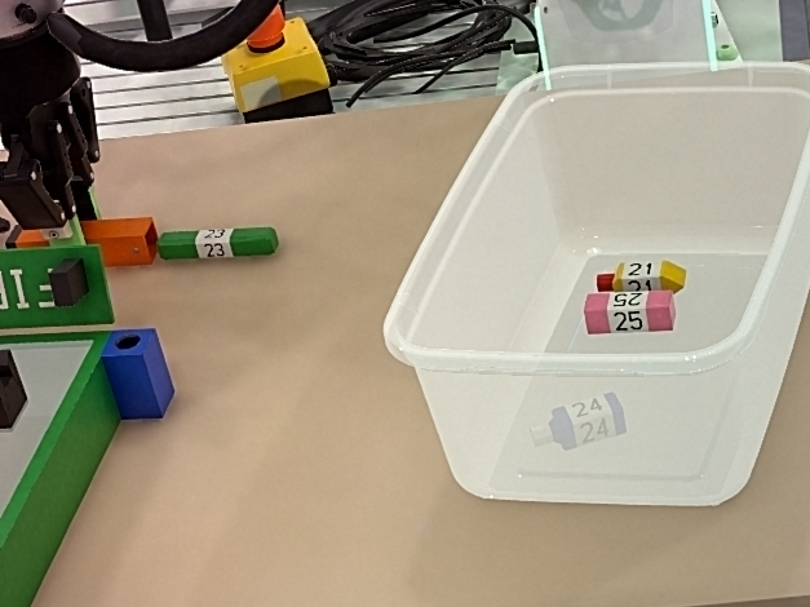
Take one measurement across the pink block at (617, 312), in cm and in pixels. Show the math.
Physical size ≈ 5.7 cm
Edge pixels: (584, 314), (675, 310)
Size in the image = √((675 - 584)² + (314 - 310)²) = 91 px
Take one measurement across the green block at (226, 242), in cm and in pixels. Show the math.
Physical size ≈ 8.4 cm
Edge pixels: (156, 246), (278, 240)
Size in the image = √((278 - 156)² + (246 - 240)²) = 122 px
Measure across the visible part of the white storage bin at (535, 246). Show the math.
Physical size ≈ 23.7 cm
Edge pixels: (413, 259), (807, 295)
Size in the image = √((807 - 413)² + (295 - 259)²) = 396 px
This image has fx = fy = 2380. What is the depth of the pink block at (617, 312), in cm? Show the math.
Distance = focal length × physical size / size in the image = 2380 × 5.7 / 91 = 149.1 cm
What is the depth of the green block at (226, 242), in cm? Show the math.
Distance = focal length × physical size / size in the image = 2380 × 8.4 / 122 = 163.9 cm
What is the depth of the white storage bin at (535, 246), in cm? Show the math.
Distance = focal length × physical size / size in the image = 2380 × 23.7 / 396 = 142.4 cm
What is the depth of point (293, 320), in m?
1.54
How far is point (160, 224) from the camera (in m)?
1.67
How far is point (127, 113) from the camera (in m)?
2.11
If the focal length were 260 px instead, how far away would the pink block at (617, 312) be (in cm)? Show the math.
Distance = focal length × physical size / size in the image = 260 × 5.7 / 91 = 16.3 cm
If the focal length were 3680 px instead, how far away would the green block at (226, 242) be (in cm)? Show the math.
Distance = focal length × physical size / size in the image = 3680 × 8.4 / 122 = 253.4 cm
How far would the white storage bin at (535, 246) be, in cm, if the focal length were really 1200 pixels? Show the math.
Distance = focal length × physical size / size in the image = 1200 × 23.7 / 396 = 71.8 cm
